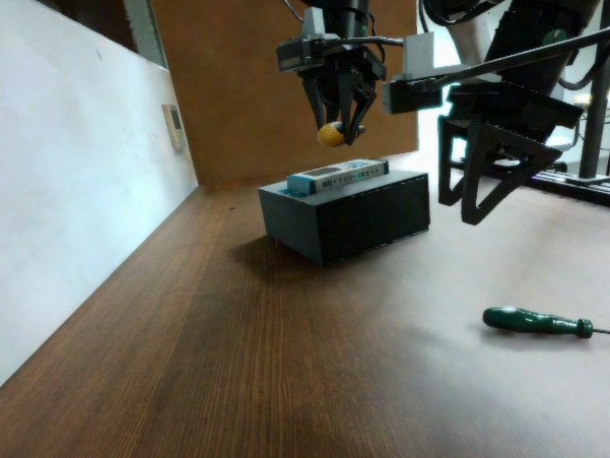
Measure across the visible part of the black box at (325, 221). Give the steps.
Physical span: about 26.2 cm
Endpoints: (265, 228), (430, 209)
Apparent span = sqrt((430 - 265)^2 + (228 - 209)^2) = 166 px
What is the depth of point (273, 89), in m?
1.22
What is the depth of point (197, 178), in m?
1.28
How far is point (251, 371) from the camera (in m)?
0.29
